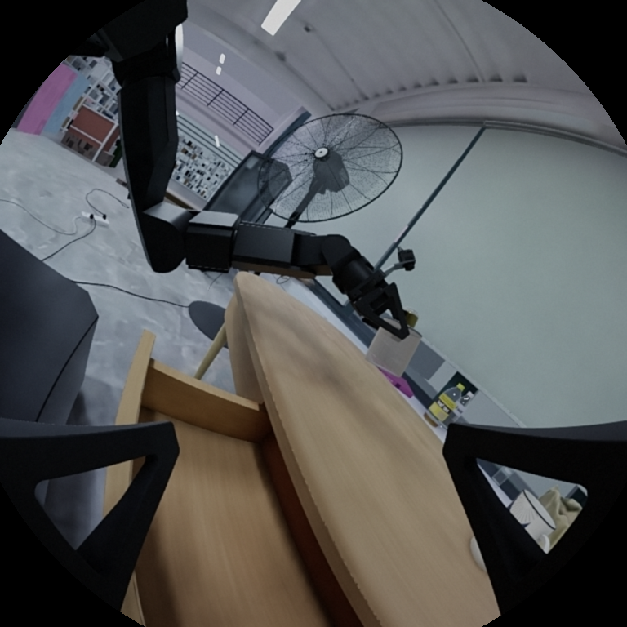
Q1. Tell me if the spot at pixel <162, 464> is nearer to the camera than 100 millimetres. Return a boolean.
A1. true

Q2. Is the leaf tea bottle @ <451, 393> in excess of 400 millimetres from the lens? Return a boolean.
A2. true

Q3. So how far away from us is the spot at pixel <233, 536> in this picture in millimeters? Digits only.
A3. 158

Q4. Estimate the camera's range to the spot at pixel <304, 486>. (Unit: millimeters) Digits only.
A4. 160

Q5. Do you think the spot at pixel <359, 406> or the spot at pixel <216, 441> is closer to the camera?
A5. spot at pixel <216, 441>

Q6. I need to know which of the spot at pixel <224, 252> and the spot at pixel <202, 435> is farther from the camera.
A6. spot at pixel <224, 252>

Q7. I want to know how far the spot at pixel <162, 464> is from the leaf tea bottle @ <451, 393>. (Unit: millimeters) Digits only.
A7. 1010

